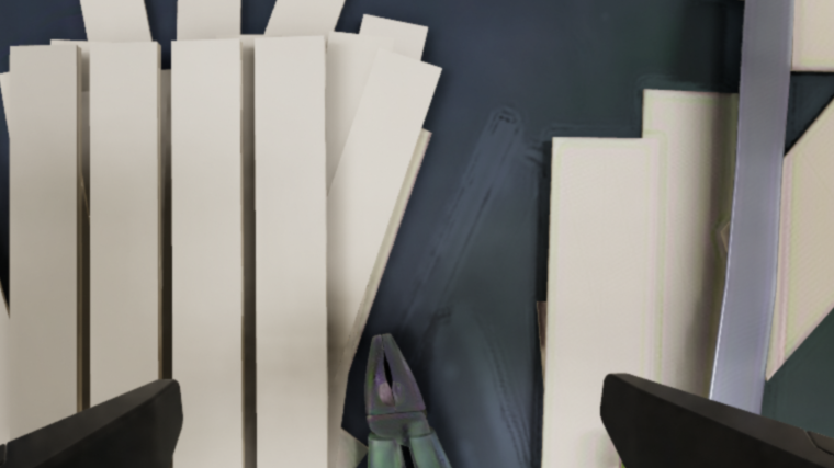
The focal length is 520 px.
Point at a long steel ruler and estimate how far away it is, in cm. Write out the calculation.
Position in the image: (753, 332)
Opposite edges: (736, 132), (785, 136)
Size in pixels = sqrt((785 - 736)**2 + (136 - 132)**2) = 49 px
Physical size ~ 1.9 cm
Depth = focal length * physical size / size in pixels = 520 * 1.9 / 49 = 20.2 cm
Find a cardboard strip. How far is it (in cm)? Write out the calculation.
Position in the image: (294, 327)
Opposite edges: (257, 368), (326, 367)
Size in pixels = sqrt((326 - 257)**2 + (368 - 367)**2) = 69 px
Physical size ~ 2.6 cm
Depth = focal length * physical size / size in pixels = 520 * 2.6 / 69 = 19.6 cm
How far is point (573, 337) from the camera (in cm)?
20.0
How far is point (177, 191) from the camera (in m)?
0.20
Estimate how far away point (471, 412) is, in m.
0.21
